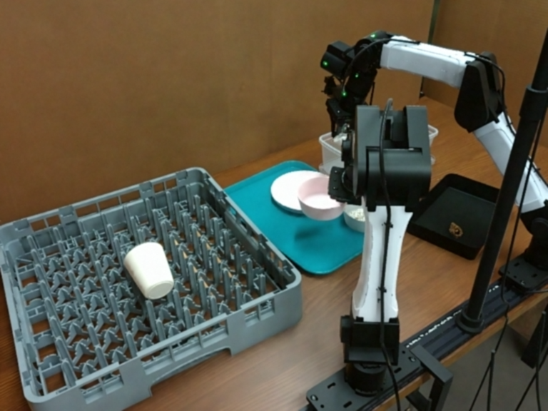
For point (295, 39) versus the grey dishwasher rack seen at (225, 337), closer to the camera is the grey dishwasher rack seen at (225, 337).
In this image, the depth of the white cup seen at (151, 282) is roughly eighty-five centimetres.
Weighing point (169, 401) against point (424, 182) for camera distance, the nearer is point (424, 182).
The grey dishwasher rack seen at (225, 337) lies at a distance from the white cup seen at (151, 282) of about sixteen centimetres.
